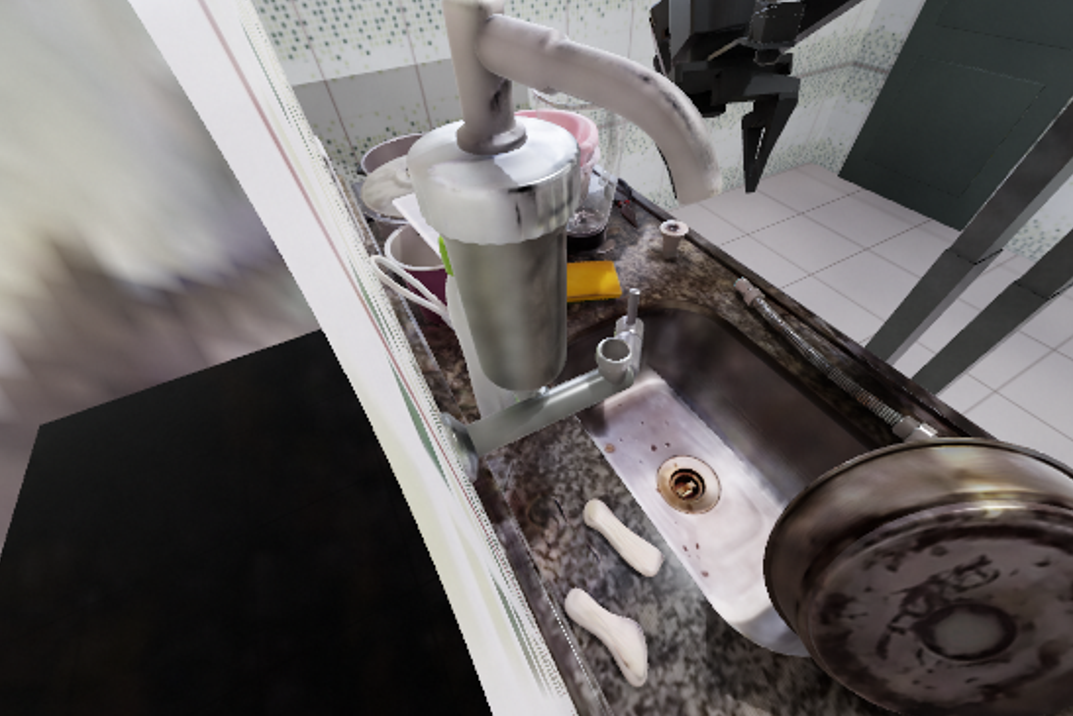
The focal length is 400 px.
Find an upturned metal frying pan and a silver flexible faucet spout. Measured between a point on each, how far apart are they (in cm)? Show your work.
Upturned metal frying pan: pixel (913, 611), depth ≈ 24.3 cm
Silver flexible faucet spout: pixel (838, 377), depth ≈ 48.2 cm
Difference in the image plane ≈ 19.4 cm
Depth difference = 48.2 - 24.3 = 23.9 cm
Straight-line distance = √(difference in the image plane² + depth difference²) = √(19.4² + 23.9²) = 30.8 cm
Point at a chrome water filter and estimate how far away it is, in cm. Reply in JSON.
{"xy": [501, 234], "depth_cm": 15.0}
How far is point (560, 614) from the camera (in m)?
0.279
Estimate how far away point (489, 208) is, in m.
0.143
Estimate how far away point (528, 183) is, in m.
0.140
